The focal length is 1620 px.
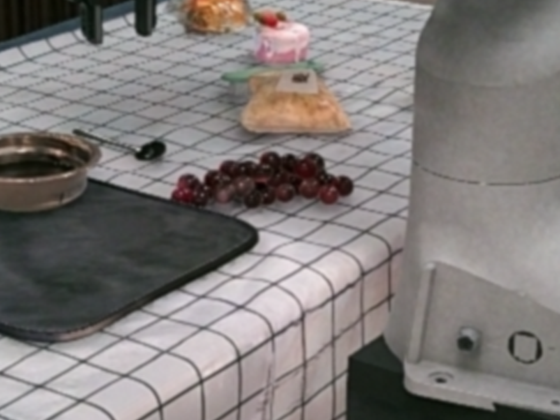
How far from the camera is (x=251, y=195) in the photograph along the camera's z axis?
1435 mm

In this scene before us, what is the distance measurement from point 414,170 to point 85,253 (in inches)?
13.68

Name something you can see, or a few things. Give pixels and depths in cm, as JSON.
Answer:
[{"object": "pink cake", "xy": [290, 46], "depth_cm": 188.2}, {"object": "bowl", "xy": [2, 173], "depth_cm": 146.7}, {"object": "bread bun", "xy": [209, 20], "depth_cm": 198.1}, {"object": "dark grey mat", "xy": [55, 276], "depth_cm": 128.4}]

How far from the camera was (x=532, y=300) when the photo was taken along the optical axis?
105.2cm

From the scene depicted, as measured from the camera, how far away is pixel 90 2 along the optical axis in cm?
147.8

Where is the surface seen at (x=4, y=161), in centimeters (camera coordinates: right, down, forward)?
(-25.6, -4.5, 149.2)

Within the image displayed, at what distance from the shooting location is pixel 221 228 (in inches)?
54.50

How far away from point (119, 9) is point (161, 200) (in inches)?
29.46

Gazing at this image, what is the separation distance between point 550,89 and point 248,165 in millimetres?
465

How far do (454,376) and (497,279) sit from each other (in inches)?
2.95

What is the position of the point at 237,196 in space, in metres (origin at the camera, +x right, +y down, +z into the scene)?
(-0.038, -0.012, 1.446)

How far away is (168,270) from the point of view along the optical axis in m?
1.297

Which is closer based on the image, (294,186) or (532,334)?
(532,334)

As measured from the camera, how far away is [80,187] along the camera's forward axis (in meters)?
1.433

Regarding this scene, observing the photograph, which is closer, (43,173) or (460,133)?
(460,133)

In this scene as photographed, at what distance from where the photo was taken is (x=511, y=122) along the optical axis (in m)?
1.039

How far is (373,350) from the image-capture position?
3.709ft

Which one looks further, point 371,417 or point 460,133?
point 371,417
